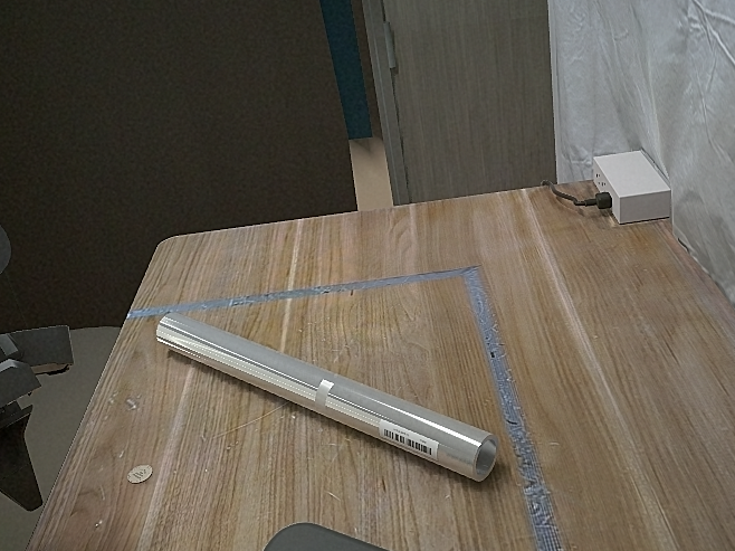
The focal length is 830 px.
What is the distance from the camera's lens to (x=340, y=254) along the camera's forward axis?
3.817 ft

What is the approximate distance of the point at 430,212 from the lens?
123.0 cm

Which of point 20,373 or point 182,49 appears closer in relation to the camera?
point 20,373

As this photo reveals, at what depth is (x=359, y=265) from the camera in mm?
1129

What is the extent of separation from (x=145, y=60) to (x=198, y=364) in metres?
1.55

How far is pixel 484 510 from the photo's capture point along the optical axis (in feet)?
2.39

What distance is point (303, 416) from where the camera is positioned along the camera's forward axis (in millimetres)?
875

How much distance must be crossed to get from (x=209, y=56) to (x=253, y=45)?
0.13 metres

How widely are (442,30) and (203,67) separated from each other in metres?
0.67

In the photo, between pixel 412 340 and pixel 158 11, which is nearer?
pixel 412 340

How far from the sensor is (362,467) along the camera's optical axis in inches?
31.35

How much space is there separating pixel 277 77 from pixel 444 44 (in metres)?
0.47

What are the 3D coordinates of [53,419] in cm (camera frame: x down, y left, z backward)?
(41.0, 89.4, -239.4)

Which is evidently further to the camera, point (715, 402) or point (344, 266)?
point (344, 266)

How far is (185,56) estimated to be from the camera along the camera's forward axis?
2273 millimetres

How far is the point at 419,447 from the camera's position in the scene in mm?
769

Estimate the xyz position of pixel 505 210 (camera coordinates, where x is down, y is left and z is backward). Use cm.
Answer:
(-9.4, -20.0, -120.1)
